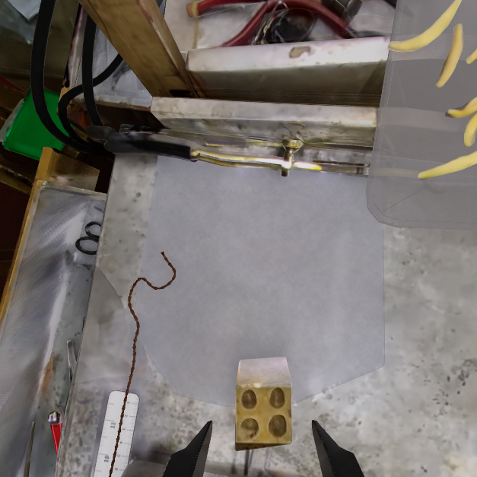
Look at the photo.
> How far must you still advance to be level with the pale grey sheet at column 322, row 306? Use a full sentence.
Looking down the gripper's axis, the fingertips are behind the pale grey sheet by 0.045 m.
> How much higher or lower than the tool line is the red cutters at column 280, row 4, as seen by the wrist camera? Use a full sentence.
In the gripper's frame, the red cutters's up/down displacement from the approach line is 0.309 m up.
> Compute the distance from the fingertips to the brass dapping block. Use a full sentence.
The separation between the fingertips and the brass dapping block measures 0.012 m.
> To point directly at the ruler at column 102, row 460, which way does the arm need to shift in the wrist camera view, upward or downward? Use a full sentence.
To face the ruler at column 102, row 460 head-on, the arm should shift in its camera frame down.
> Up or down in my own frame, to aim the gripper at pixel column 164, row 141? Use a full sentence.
In gripper coordinates, pointing straight at pixel column 164, row 141 requires the gripper to move up.
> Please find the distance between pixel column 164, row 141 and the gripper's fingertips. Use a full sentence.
Measured from the fingertips, pixel column 164, row 141 is 0.210 m away.
